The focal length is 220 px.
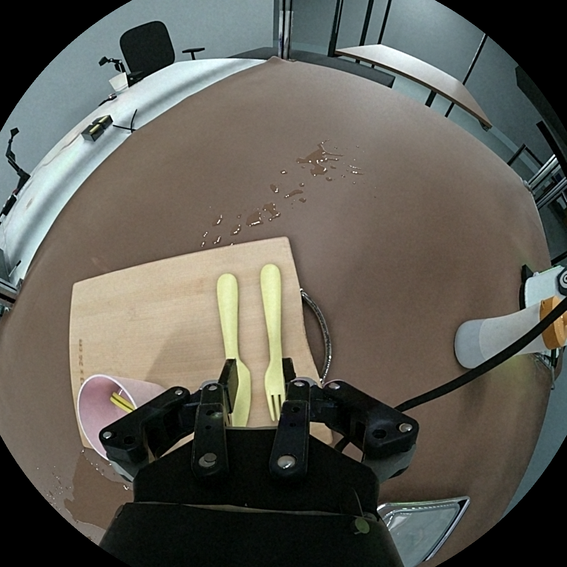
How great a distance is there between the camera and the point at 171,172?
0.322 m

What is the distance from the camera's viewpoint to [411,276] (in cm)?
26.9

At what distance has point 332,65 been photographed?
0.754m

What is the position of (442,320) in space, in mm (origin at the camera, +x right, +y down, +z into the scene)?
(219, 52, 248)

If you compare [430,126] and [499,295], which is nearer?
[499,295]

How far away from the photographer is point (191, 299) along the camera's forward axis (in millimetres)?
231

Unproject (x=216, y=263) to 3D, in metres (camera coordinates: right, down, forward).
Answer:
(-0.077, -0.023, 0.246)

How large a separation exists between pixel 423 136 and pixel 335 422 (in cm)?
65.6

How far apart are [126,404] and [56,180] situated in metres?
0.723

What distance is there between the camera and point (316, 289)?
0.844 ft

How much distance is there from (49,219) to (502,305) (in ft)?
3.253

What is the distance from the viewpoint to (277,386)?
20.1 centimetres

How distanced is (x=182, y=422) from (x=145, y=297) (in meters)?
0.182

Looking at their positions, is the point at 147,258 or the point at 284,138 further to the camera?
the point at 284,138

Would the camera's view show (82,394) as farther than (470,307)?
No

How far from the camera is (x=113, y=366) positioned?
0.198 m

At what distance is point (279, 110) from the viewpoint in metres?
0.403
